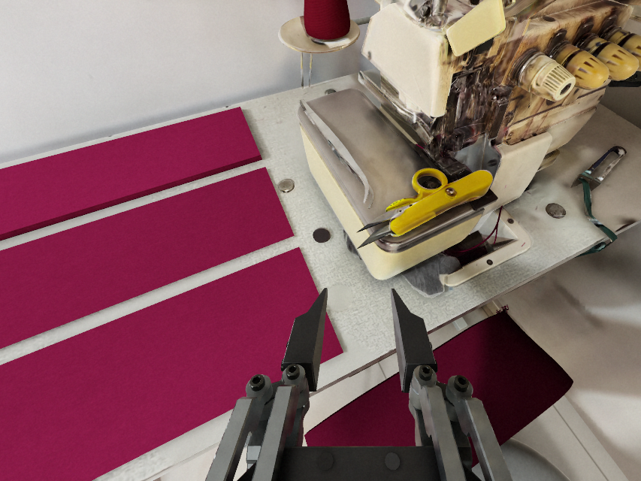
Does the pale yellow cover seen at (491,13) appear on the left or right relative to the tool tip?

Right.

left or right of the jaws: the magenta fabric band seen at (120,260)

Left.

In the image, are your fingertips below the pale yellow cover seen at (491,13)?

Yep.

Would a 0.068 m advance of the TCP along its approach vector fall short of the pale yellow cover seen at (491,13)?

Nope.

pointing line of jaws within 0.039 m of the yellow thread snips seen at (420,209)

Nope.

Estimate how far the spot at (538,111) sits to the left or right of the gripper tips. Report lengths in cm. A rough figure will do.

Right: 17 cm.

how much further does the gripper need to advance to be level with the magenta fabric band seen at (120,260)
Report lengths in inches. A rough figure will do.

4 in.

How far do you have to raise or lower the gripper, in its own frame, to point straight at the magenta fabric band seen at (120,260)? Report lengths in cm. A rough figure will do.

Down: 5 cm.

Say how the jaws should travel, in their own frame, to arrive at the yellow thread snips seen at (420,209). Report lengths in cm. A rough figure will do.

Right: 5 cm, then up: 3 cm, then forward: 5 cm.

